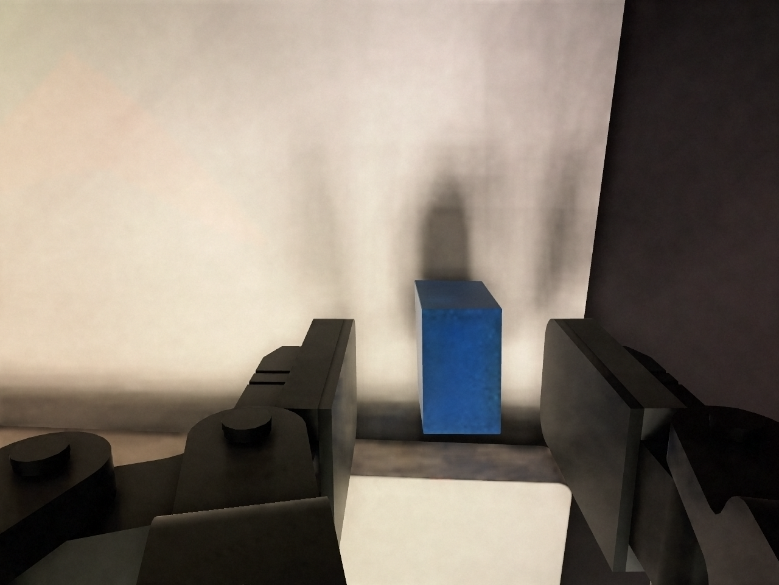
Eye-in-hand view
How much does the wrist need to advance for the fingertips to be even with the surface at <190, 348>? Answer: 2.1 cm.
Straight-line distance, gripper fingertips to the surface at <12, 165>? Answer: 8.9 cm.
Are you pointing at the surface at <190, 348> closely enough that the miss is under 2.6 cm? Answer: Nope.
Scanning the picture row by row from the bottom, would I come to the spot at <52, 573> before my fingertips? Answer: Yep.
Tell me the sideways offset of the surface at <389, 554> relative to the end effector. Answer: Left 1.1 cm.
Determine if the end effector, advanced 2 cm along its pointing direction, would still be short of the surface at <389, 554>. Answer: Nope.
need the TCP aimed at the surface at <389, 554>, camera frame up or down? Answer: Down.
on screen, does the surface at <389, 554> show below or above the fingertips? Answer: Below.
